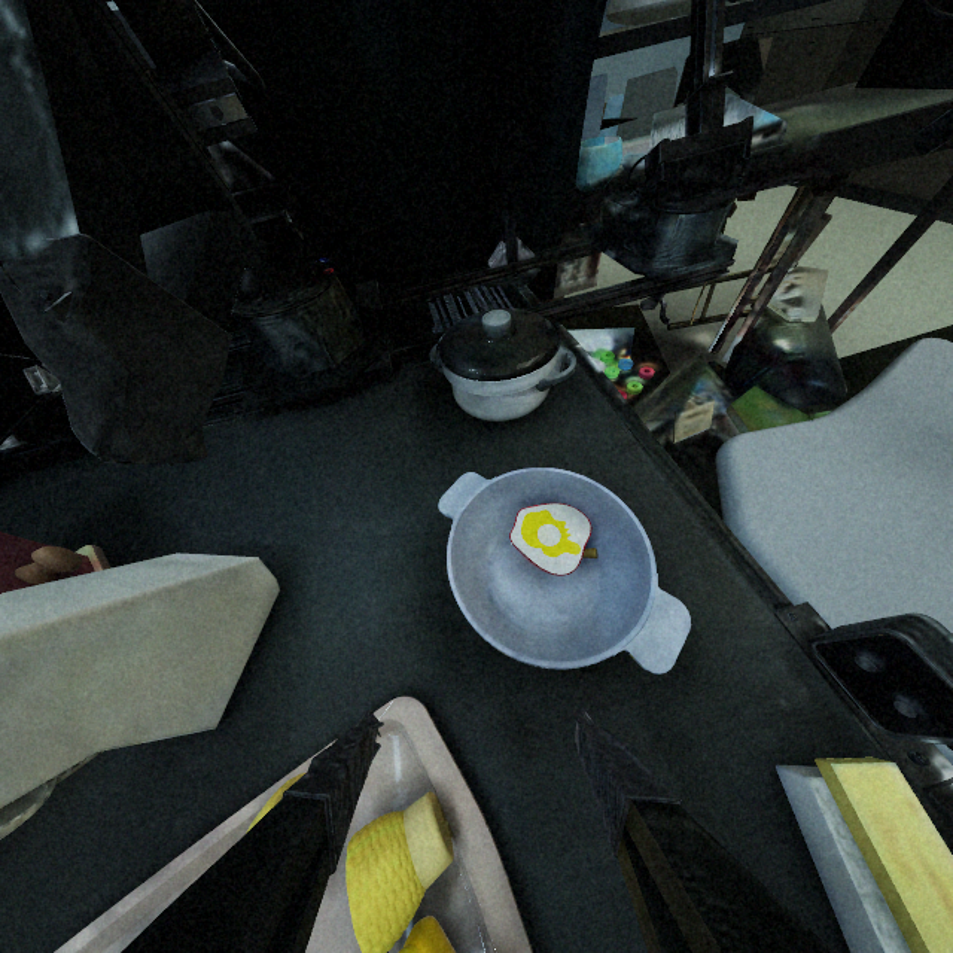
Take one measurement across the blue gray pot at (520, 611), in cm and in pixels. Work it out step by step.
Physical size ≈ 12.0 cm
Opposite edges: (447, 564), (657, 573)
Size in the image = √((657 − 447)² + (573 − 564)²) = 210 px
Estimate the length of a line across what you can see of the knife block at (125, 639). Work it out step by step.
Physical size ≈ 10.0 cm
Opposite edges: (110, 569), (149, 741)
Size in the image = √((149 − 110)² + (741 − 569)²) = 176 px
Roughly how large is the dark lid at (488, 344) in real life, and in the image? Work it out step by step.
Physical size ≈ 11.8 cm
Opposite edges: (437, 344), (561, 344)
Size in the image = 561 − 437 = 124 px
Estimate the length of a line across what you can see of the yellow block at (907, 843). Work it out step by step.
Physical size ≈ 3.0 cm
Opposite edges: (866, 864), (936, 829)
Size in the image = √((936 − 866)² + (864 − 829)²) = 78 px
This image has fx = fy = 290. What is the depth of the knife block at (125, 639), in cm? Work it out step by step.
Depth = focal length × physical size / size in the image = 290 × 10.0 / 176 = 16.5 cm
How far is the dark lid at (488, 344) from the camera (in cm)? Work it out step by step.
Depth = focal length × physical size / size in the image = 290 × 11.8 / 124 = 27.6 cm
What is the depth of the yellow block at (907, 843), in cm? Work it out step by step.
Depth = focal length × physical size / size in the image = 290 × 3.0 / 78 = 11.2 cm
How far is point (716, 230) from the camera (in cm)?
38.9
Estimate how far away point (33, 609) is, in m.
0.128
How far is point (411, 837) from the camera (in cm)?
13.1
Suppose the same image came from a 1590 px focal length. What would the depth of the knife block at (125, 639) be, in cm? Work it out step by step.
Depth = focal length × physical size / size in the image = 1590 × 10.0 / 176 = 90.3 cm
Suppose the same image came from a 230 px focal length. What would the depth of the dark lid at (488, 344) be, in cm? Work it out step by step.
Depth = focal length × physical size / size in the image = 230 × 11.8 / 124 = 21.9 cm
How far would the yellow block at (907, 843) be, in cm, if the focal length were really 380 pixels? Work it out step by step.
Depth = focal length × physical size / size in the image = 380 × 3.0 / 78 = 14.6 cm
